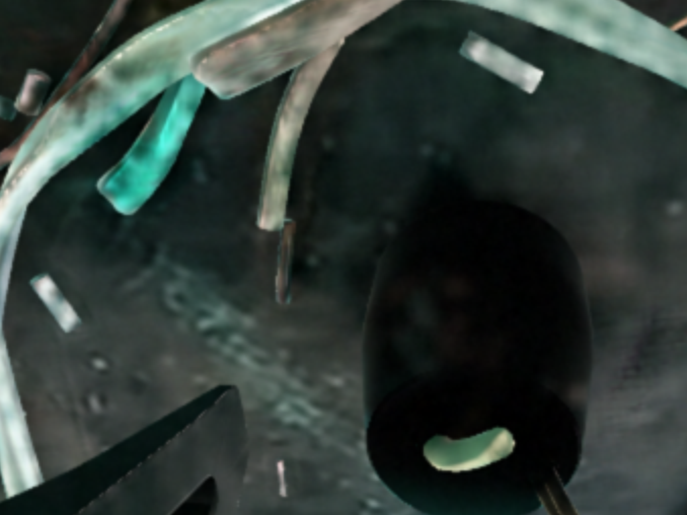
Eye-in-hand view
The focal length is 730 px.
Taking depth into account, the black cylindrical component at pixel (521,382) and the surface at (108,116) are 7.5 cm apart.
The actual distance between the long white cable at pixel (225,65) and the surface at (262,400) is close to 8.3 cm.
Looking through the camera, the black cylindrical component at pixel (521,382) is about 9.5 cm away.
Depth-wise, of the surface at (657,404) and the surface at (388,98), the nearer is the surface at (388,98).
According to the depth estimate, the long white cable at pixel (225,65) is 10.5 cm from the camera.
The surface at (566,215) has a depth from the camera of 13.0 cm.
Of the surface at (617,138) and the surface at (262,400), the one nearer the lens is the surface at (617,138).
